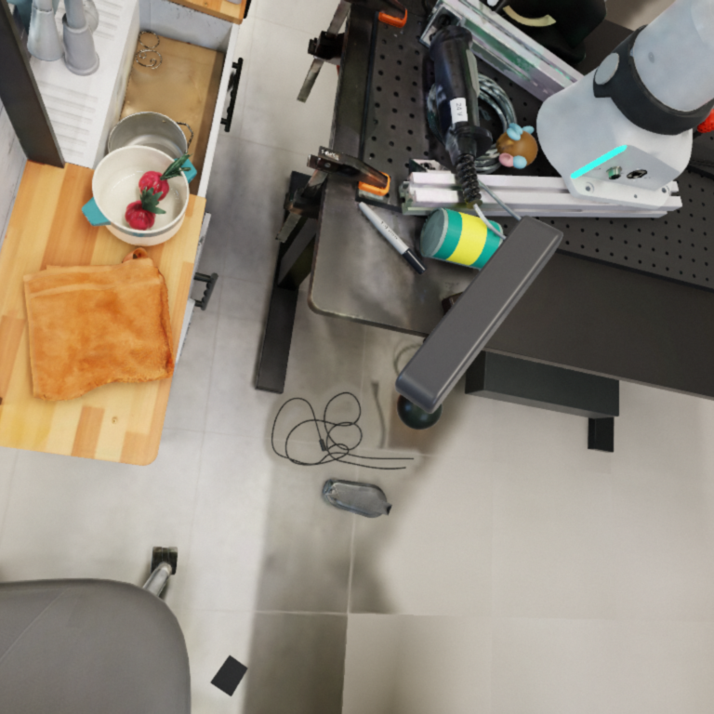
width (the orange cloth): 17.6 centimetres
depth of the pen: 68.8 centimetres
